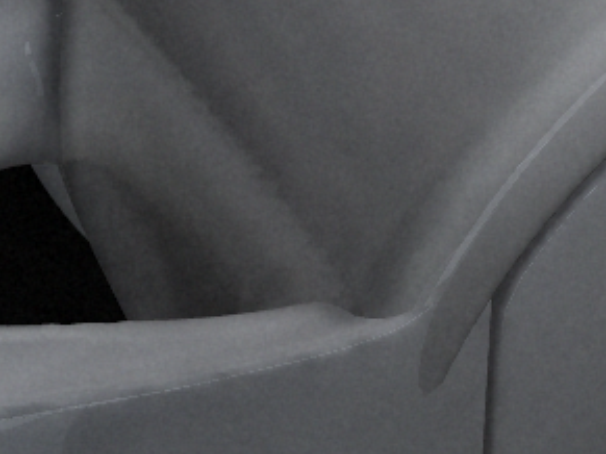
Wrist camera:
* **depth reading for the spot at (113, 71):** 23.1cm
* **camera range to the spot at (488, 223):** 14.8cm
* **the spot at (523, 150) depth:** 14.7cm
* **the spot at (594, 88) depth estimate:** 14.6cm
* **the spot at (575, 350) ↔ the spot at (419, 325) distance:** 1.3cm
* **Distance (the spot at (73, 250), the spot at (594, 88)):** 19.8cm
* **d(the spot at (113, 71), the spot at (488, 223)):** 9.3cm
